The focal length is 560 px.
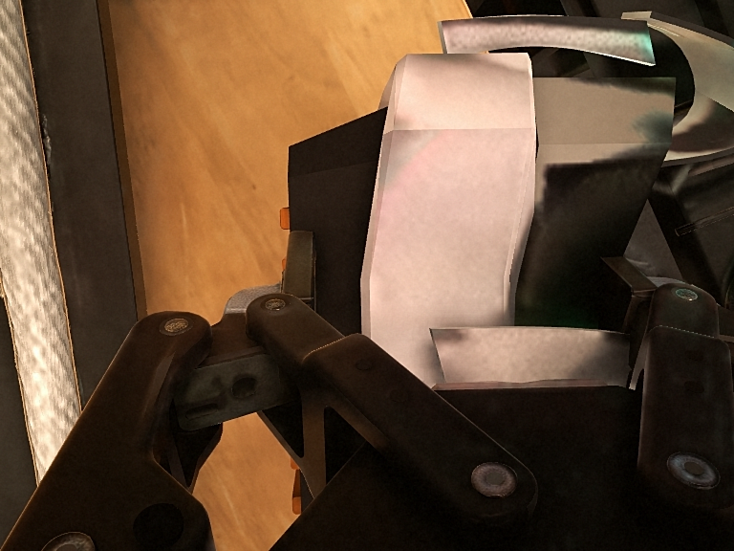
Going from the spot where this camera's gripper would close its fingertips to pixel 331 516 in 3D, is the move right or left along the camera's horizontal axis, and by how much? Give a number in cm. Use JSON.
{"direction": "left", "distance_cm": 2.4}

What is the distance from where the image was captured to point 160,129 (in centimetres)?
26.6

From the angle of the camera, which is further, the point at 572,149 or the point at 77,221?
the point at 77,221

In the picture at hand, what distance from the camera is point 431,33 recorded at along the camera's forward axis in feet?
0.885

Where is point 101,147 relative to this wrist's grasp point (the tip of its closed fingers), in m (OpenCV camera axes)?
(-0.119, -0.040, 0.044)

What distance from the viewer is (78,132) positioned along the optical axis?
208 millimetres

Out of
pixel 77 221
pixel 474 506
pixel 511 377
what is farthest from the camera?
pixel 77 221

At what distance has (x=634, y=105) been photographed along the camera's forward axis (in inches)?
5.70

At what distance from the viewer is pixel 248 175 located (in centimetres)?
27.1

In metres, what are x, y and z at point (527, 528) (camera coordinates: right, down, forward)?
(0.020, 0.031, 0.068)

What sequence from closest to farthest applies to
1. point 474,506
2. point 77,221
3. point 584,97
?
point 474,506 → point 584,97 → point 77,221

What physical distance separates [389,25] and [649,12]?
132 mm

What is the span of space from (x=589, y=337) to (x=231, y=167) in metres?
0.196

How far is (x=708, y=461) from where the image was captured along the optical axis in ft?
0.229

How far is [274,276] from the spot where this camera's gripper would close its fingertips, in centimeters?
13.0

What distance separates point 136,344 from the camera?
0.098 meters

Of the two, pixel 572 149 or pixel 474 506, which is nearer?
pixel 474 506

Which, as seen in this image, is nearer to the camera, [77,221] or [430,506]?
[430,506]

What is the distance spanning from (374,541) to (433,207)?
7.9 centimetres

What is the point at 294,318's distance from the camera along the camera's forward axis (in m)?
0.106

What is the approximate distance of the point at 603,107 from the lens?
144 mm

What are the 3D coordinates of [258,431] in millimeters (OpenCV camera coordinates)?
(-55, 80, 286)

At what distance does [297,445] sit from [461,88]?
0.297ft

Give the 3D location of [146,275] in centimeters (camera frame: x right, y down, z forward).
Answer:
(-10.7, 0.0, 27.3)

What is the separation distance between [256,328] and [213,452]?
0.206 m

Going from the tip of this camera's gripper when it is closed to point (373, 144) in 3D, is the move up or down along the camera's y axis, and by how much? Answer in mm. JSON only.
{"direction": "up", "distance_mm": 25}

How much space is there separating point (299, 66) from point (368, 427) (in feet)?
0.742
